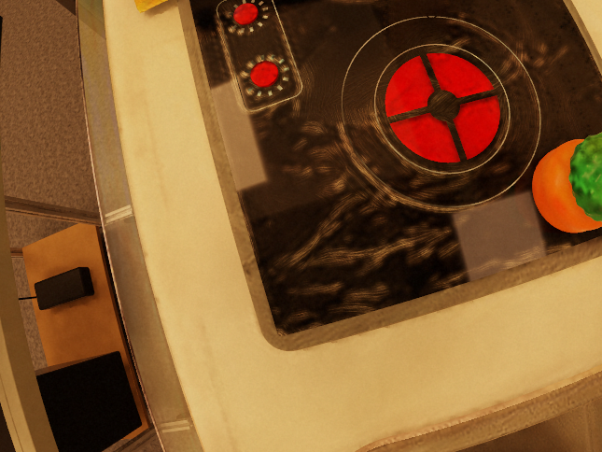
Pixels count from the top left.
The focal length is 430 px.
the toy carrot at [593, 181]/the surface at [507, 200] closer to camera - the toy carrot at [593, 181]
further back: the surface at [600, 392] or the surface at [90, 215] - the surface at [90, 215]
the surface at [397, 119] observed depth - 0.178m
camera depth of the surface at [48, 122] - 0.965m
the surface at [231, 225] distance from viewpoint - 0.186m
